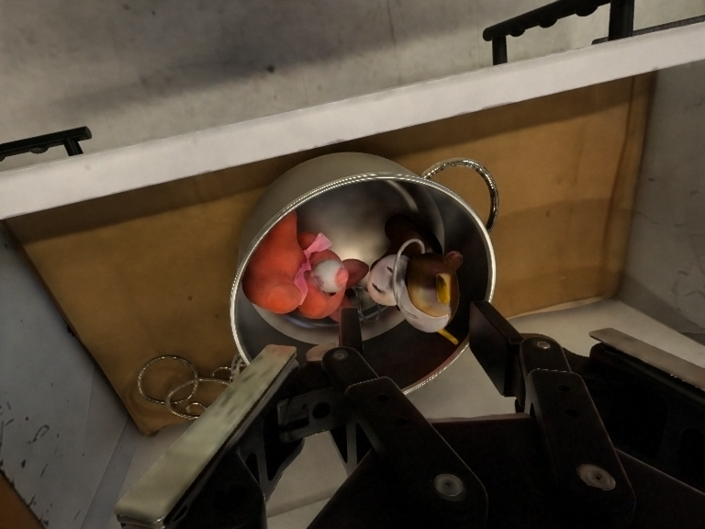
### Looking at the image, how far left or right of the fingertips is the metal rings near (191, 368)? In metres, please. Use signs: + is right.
-0.117

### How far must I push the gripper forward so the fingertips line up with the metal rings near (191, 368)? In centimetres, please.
5.3

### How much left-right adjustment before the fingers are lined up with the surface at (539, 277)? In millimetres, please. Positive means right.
107

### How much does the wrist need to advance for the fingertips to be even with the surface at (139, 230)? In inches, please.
1.4

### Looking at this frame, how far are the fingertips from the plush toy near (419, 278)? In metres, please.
0.023

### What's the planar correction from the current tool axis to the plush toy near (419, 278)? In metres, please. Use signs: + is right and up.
0.006, 0.012

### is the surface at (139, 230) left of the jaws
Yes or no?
Yes

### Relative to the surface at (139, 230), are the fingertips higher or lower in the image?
Lower

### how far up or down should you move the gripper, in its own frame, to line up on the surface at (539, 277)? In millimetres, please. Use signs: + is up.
-16

